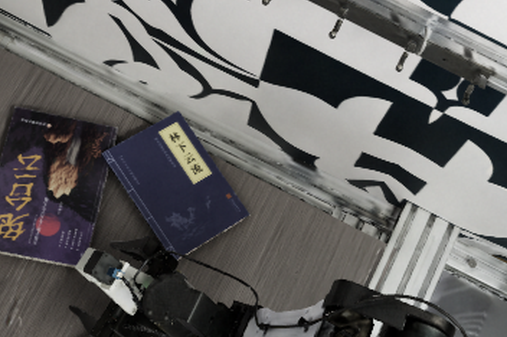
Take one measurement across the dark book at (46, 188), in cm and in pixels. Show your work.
Real span ≈ 20.9 cm
Endpoints: (30, 259), (64, 116)
Apparent span = √((64 - 30)² + (259 - 116)²) = 147 px
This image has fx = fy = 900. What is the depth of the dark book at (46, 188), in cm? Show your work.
Distance from the camera = focal length × real span / apparent span = 900 × 20.9 / 147 = 128.0 cm
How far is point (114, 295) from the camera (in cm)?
107.3
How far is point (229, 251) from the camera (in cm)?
127.2
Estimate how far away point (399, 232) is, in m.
1.319
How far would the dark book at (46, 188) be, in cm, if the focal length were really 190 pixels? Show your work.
Distance from the camera = focal length × real span / apparent span = 190 × 20.9 / 147 = 27.0 cm
